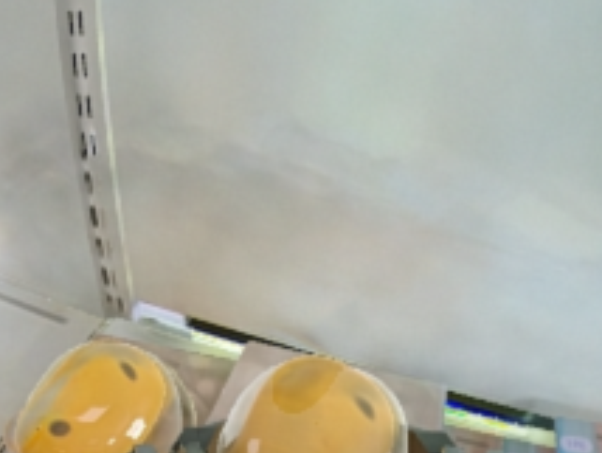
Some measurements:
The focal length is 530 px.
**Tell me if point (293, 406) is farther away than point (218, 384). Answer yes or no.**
no

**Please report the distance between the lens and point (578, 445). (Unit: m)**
0.239 m

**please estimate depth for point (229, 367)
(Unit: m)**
0.336 m

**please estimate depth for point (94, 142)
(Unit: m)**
0.300 m

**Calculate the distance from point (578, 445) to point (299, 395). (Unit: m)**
0.167 m

